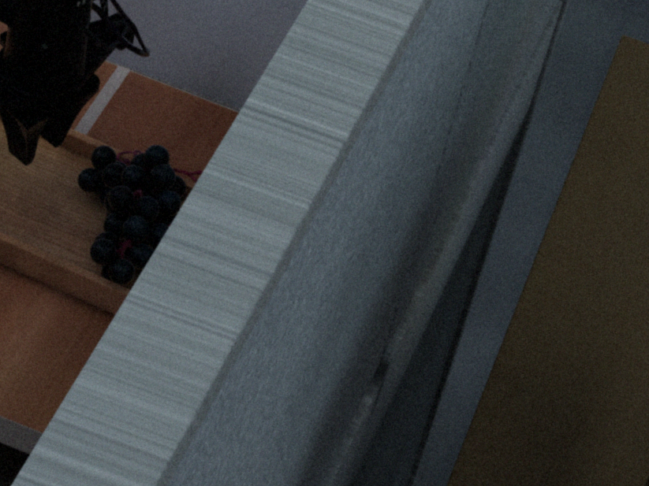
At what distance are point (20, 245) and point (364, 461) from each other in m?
0.361

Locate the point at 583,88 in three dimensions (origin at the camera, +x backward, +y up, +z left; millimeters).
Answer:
(-3931, 207, -346)

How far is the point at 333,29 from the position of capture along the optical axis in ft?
4.970

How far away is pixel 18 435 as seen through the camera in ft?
7.131

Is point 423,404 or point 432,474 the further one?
point 432,474

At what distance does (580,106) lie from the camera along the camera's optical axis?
3.898m

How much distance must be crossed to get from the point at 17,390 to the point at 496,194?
0.735 meters

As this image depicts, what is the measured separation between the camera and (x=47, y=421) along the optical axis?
2.174 metres

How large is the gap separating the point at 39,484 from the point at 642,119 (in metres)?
1.490

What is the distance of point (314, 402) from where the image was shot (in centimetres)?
185.6

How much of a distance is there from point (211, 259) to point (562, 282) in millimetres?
1115

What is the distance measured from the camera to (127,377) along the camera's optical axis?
4.215ft

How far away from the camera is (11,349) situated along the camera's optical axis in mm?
2225

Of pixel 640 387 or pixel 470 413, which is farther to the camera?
pixel 470 413

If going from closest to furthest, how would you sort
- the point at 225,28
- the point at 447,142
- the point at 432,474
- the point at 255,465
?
the point at 255,465
the point at 447,142
the point at 225,28
the point at 432,474

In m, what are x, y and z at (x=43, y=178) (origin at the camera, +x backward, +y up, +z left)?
(-2.368, 0.052, 0.226)

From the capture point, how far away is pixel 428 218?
7.183 feet
